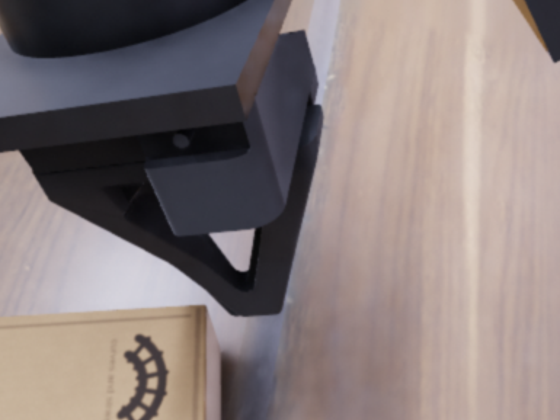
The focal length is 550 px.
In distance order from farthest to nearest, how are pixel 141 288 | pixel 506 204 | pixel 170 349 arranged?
1. pixel 506 204
2. pixel 141 288
3. pixel 170 349

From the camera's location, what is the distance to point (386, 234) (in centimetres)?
29.1

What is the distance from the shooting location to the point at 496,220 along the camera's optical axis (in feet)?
0.972

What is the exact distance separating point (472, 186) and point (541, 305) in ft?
0.245

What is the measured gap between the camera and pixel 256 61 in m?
0.088

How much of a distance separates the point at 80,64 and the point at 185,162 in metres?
0.028

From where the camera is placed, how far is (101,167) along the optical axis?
0.410 ft

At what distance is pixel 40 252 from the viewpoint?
0.284 metres

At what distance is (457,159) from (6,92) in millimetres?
266

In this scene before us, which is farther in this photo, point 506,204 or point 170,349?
point 506,204

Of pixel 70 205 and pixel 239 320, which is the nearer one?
pixel 70 205

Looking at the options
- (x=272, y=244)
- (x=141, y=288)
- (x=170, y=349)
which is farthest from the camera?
(x=141, y=288)

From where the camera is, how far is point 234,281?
0.556ft

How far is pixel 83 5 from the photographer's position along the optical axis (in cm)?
9.6

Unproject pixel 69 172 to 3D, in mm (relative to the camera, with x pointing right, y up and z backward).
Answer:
(-47, 9, -127)

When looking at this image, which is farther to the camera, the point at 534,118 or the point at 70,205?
the point at 534,118

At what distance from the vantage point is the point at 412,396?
25.3cm

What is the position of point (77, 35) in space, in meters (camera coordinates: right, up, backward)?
(-0.036, 0.031, -0.099)

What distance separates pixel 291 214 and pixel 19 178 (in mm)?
221

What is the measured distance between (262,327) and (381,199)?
0.096 meters

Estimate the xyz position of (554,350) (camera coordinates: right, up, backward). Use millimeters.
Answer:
(136, -70, -263)

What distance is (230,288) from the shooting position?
0.554 feet

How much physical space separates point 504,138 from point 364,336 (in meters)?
0.152
